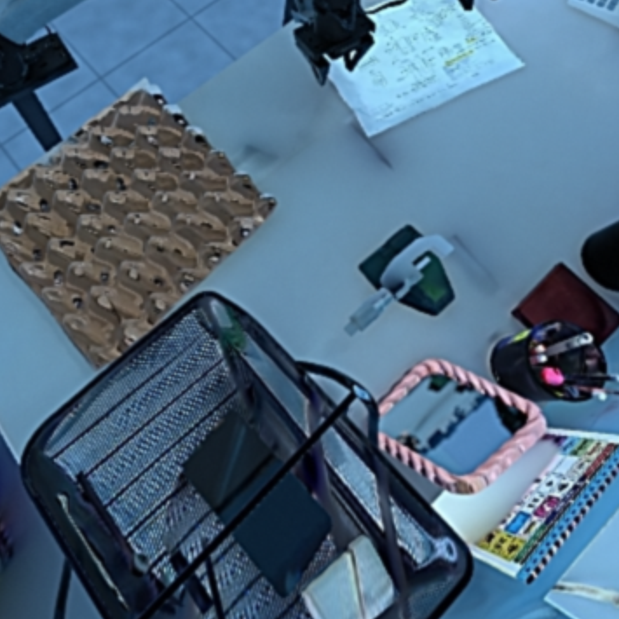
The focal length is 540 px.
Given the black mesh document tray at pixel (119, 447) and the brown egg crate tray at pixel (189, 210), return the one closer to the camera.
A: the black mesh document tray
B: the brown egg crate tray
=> A
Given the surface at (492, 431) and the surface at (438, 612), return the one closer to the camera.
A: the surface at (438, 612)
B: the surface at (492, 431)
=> A
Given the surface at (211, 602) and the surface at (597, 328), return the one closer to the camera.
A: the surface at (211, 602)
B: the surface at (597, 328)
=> A
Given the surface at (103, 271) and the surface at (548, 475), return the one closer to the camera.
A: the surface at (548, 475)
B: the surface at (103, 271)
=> A
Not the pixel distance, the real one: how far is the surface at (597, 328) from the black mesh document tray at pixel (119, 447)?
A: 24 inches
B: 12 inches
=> A
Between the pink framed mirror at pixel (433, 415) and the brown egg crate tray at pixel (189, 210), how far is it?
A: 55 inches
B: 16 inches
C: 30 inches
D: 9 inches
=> B
